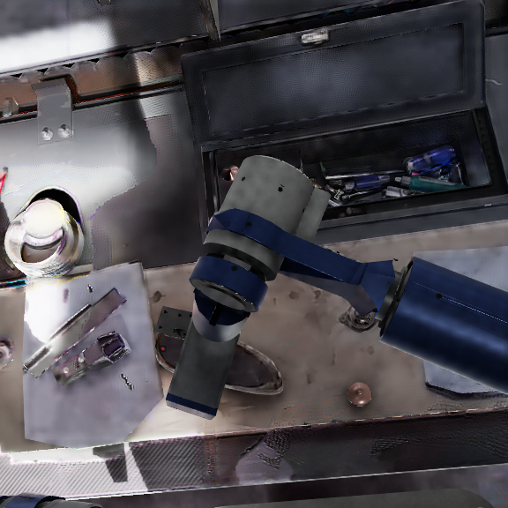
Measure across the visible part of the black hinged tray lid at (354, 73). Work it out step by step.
Real span ≈ 36.3 cm
Edge pixels: (187, 102), (484, 51)
Span in the image = √((484 - 187)² + (102 - 51)²) = 301 px
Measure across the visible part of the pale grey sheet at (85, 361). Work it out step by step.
Real span ≈ 21.2 cm
Edge pixels: (72, 274), (99, 446)
Span in the image = √((99 - 72)² + (446 - 274)²) = 174 px
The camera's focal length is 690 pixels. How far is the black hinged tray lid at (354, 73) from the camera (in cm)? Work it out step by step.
Distance from the camera = focal length × real span / span in the image = 690 × 36.3 / 301 = 83.2 cm
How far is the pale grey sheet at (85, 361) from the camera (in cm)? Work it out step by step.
Distance from the camera = focal length × real span / span in the image = 690 × 21.2 / 174 = 84.1 cm
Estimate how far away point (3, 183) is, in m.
0.942
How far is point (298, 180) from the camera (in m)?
0.458
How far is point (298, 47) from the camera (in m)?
0.846
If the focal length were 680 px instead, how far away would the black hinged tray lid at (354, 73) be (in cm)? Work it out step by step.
Distance from the camera = focal length × real span / span in the image = 680 × 36.3 / 301 = 82.0 cm
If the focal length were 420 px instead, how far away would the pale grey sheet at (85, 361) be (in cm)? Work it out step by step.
Distance from the camera = focal length × real span / span in the image = 420 × 21.2 / 174 = 51.2 cm
